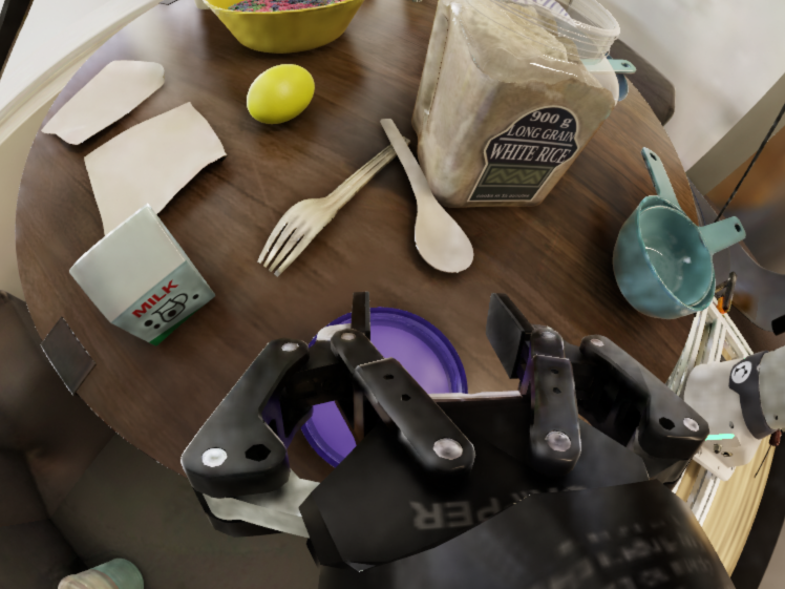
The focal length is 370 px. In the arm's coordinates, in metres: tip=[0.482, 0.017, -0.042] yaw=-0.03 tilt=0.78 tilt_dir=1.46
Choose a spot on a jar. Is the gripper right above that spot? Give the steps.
Jar: pixel (508, 96)
Spot straight below the gripper: (407, 338)
Error right in the picture ≈ 0.039 m
Error up in the picture ≈ 0.094 m
Picture right, in the arm's axes = (cos(yaw), sin(yaw)) = (cos(-0.03), sin(-0.03)) = (1.000, -0.030)
Picture up, in the arm's axes = (-sin(yaw), cos(yaw)) = (0.030, 1.000)
Move = error right * picture right + error up * picture up = 0.039 * (1.000, -0.030) + 0.094 * (0.030, 1.000) = (0.042, 0.093) m
Target = tip + move = (0.482, 0.017) + (0.042, 0.093) = (0.524, 0.110) m
Distance to move = sqrt(0.042^2 + 0.093^2) = 0.102 m
Lined up (within 0.02 m)? 0.102 >= 0.02, so no
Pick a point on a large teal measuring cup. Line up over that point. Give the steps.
Large teal measuring cup: pixel (643, 282)
Spot straight below the gripper: (407, 338)
Error right in the picture ≈ 0.162 m
Error up in the picture ≈ 0.028 m
Picture right, in the arm's axes = (cos(yaw), sin(yaw)) = (cos(-0.03), sin(-0.03)) = (1.000, -0.030)
Picture up, in the arm's axes = (-sin(yaw), cos(yaw)) = (0.030, 1.000)
Move = error right * picture right + error up * picture up = 0.162 * (1.000, -0.030) + 0.028 * (0.030, 1.000) = (0.163, 0.023) m
Target = tip + move = (0.482, 0.017) + (0.163, 0.023) = (0.645, 0.040) m
Distance to move = sqrt(0.163^2 + 0.023^2) = 0.165 m
Already lined up (within 0.02 m)? 0.165 >= 0.02, so no
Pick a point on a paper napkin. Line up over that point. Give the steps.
Paper napkin: pixel (142, 175)
Spot straight below the gripper: (407, 338)
Error right in the picture ≈ -0.196 m
Error up in the picture ≈ 0.120 m
Picture right, in the arm's axes = (cos(yaw), sin(yaw)) = (cos(-0.03), sin(-0.03)) = (1.000, -0.030)
Picture up, in the arm's axes = (-sin(yaw), cos(yaw)) = (0.030, 1.000)
Move = error right * picture right + error up * picture up = -0.196 * (1.000, -0.030) + 0.120 * (0.030, 1.000) = (-0.192, 0.126) m
Target = tip + move = (0.482, 0.017) + (-0.192, 0.126) = (0.290, 0.143) m
Distance to move = sqrt((-0.192)^2 + 0.126^2) = 0.230 m
Already lined up (within 0.02 m)? 0.230 >= 0.02, so no
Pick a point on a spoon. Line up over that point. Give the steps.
Spoon: pixel (453, 250)
Spot straight below the gripper: (407, 338)
Error right in the picture ≈ 0.034 m
Error up in the picture ≈ 0.060 m
Picture right, in the arm's axes = (cos(yaw), sin(yaw)) = (cos(-0.03), sin(-0.03)) = (1.000, -0.030)
Picture up, in the arm's axes = (-sin(yaw), cos(yaw)) = (0.030, 1.000)
Move = error right * picture right + error up * picture up = 0.034 * (1.000, -0.030) + 0.060 * (0.030, 1.000) = (0.036, 0.059) m
Target = tip + move = (0.482, 0.017) + (0.036, 0.059) = (0.518, 0.076) m
Distance to move = sqrt(0.036^2 + 0.059^2) = 0.069 m
Already lined up (within 0.02 m)? 0.069 >= 0.02, so no
